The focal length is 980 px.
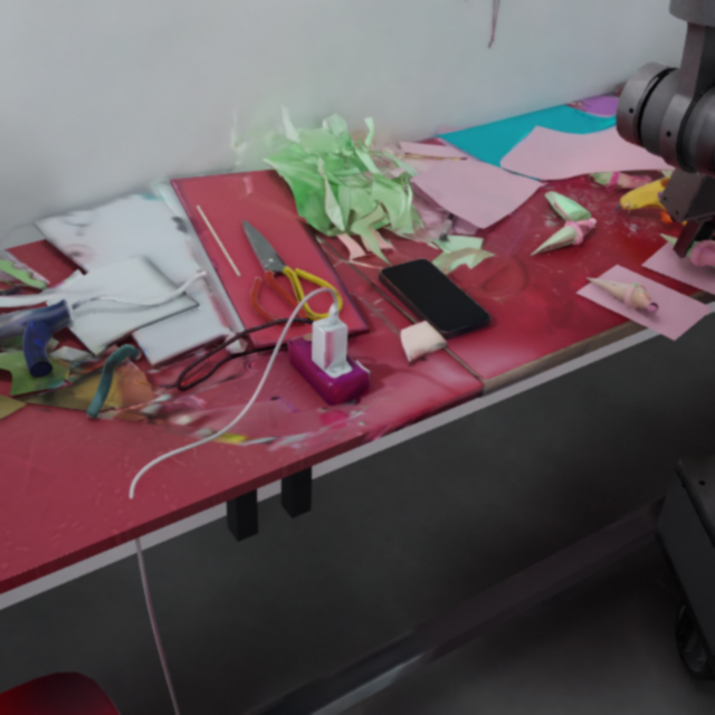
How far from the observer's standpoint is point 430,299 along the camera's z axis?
127.8cm

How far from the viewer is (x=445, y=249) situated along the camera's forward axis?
1398 mm

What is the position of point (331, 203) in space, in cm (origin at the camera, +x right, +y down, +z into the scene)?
(-3.7, -21.5, 137.7)

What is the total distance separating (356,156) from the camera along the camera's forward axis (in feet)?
4.89

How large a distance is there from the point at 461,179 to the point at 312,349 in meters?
0.54

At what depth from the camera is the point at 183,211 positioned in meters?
1.40

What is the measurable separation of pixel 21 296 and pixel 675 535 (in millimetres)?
1030

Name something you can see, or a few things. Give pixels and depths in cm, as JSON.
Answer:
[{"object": "purple paper sheet", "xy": [604, 106], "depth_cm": 180.9}, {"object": "black phone", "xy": [421, 289], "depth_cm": 129.6}, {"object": "white sheet", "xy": [120, 222], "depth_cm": 136.6}]

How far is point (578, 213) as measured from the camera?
1471mm

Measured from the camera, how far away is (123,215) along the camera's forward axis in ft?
4.54

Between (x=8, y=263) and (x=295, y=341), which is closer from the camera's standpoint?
(x=295, y=341)

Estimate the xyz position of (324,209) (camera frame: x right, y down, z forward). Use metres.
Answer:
(-0.048, -0.214, 1.422)

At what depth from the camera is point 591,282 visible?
1344mm

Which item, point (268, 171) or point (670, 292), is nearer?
point (670, 292)

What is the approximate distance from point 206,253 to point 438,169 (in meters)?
0.43

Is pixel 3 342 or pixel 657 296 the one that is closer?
pixel 3 342

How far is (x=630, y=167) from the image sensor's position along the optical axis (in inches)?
59.52

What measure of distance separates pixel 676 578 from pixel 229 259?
857 millimetres
